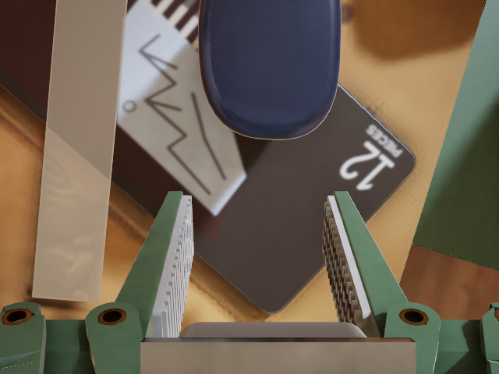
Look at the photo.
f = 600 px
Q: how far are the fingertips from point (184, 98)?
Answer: The distance from the fingertips to point (184, 98) is 8.3 cm.
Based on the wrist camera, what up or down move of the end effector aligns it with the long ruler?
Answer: On the wrist cam picture, the long ruler is away from where the fingers aim, vertically, by 0.2 cm up.
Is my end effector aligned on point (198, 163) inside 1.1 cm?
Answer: no
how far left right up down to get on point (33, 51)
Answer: Lining up the fingers on point (33, 51) means moving them 9.5 cm to the left and 4.4 cm up.
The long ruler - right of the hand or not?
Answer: no
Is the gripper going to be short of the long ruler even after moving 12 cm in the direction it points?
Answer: no
